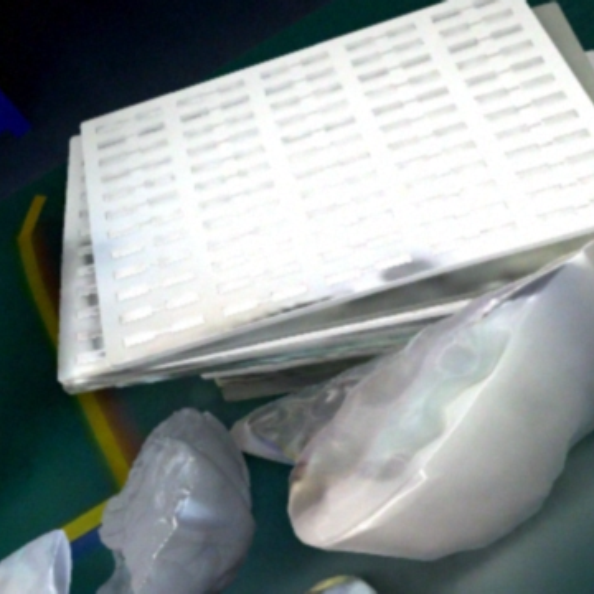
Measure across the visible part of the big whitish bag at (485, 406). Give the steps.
Physical size ≈ 13.0 cm
Opposite edges: (442, 319), (538, 511)
Apparent size = √((538 − 442)² + (511 − 319)²) = 215 px
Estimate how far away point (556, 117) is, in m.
0.51
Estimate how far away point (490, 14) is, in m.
0.56
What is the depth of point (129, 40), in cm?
196.2
